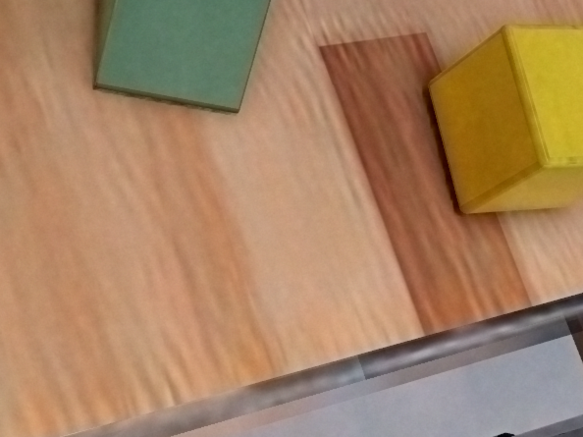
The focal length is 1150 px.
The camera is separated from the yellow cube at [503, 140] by 22.2 cm.
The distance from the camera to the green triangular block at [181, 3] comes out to 21.0 cm.
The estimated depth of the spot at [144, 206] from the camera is 20.9 cm.
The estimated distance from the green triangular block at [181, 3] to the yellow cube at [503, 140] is 6.7 cm.
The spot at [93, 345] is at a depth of 19.7 cm.
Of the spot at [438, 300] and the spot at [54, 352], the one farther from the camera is the spot at [438, 300].
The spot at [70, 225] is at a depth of 20.2 cm.
